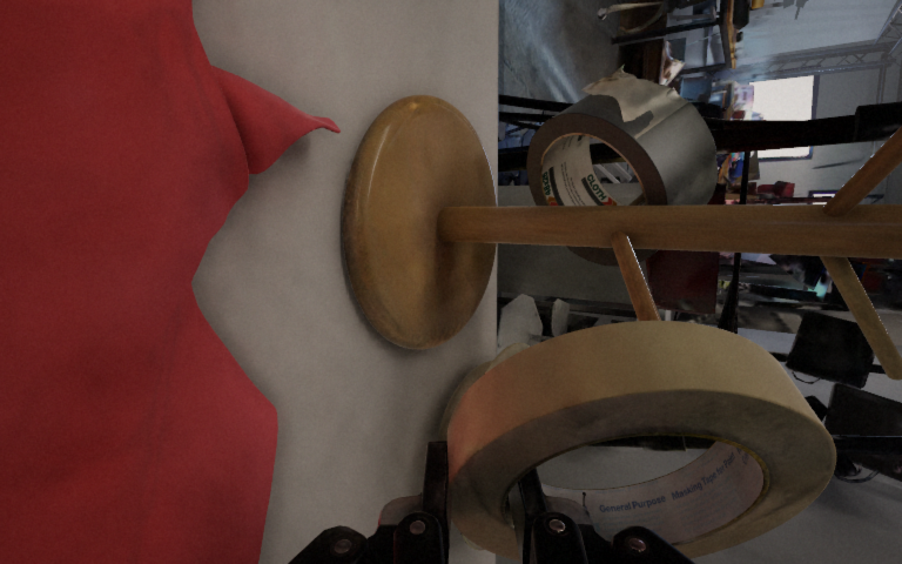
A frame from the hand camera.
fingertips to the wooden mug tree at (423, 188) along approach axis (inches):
5.9
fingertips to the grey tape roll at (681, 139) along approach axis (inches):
4.5
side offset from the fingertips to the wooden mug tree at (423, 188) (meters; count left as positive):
0.026
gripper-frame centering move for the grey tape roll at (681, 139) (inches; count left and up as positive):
[-4.5, 4.6]
